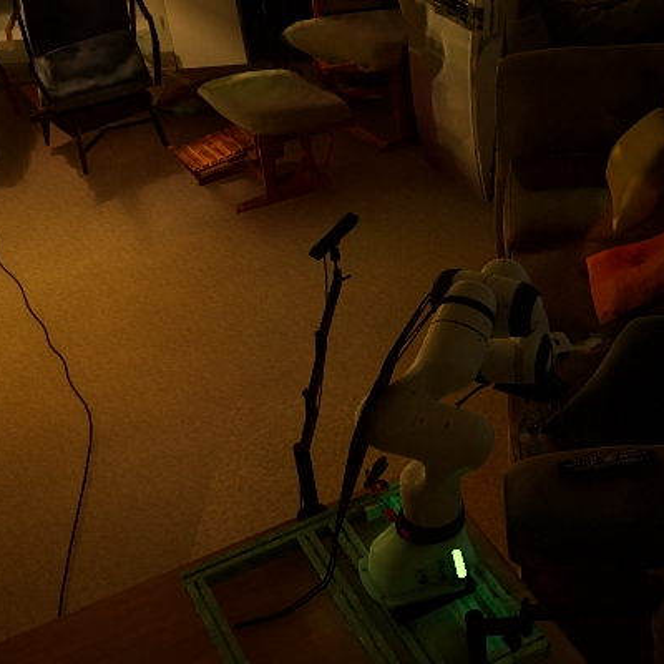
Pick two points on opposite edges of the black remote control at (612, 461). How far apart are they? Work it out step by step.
True span ≈ 20.8 cm
Endpoints: (556, 468), (657, 456)
Span in pixels = √((657 - 556)² + (468 - 456)²) = 102 px
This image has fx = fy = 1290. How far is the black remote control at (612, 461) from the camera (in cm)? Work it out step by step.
Distance = focal length × true span / span in pixels = 1290 × 20.8 / 102 = 263.1 cm
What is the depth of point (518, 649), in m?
2.33
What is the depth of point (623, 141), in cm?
390.6
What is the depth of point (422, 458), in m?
2.25
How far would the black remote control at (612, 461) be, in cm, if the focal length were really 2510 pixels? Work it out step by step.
Distance = focal length × true span / span in pixels = 2510 × 20.8 / 102 = 511.8 cm
